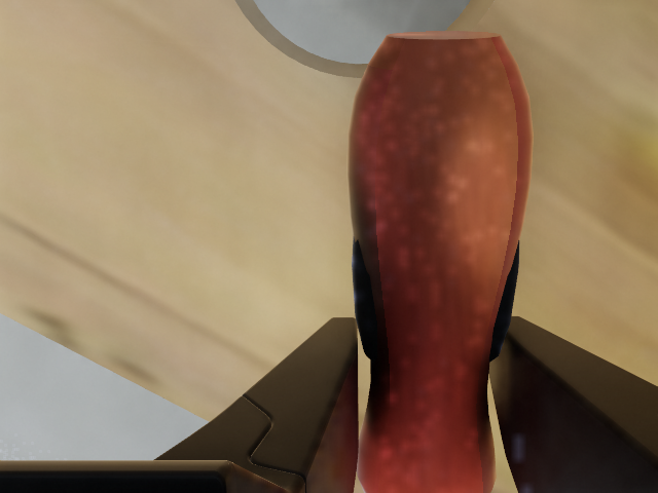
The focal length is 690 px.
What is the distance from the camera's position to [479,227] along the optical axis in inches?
3.26

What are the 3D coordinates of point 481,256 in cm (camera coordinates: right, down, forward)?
(1.9, 0.1, 8.5)

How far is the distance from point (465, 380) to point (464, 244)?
22 millimetres

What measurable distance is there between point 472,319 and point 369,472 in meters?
0.030

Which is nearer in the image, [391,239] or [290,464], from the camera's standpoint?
[290,464]

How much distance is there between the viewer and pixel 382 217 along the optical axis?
0.085 metres

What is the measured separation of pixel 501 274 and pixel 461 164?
17 mm

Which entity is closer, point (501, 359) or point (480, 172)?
point (480, 172)

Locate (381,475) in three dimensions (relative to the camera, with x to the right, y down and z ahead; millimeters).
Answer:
(8, 33, 101)

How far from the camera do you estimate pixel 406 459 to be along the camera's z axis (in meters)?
0.098

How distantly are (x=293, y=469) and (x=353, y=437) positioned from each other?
0.112 ft

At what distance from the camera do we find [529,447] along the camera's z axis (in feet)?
0.295

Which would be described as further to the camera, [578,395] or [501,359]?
[501,359]

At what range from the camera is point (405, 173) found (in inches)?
3.19

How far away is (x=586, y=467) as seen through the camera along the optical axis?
0.074 metres

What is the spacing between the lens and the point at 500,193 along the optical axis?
0.082m

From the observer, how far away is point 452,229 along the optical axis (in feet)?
0.270

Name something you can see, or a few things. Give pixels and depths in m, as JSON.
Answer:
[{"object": "red handled ratchet wrench", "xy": [447, 237], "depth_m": 0.083}]
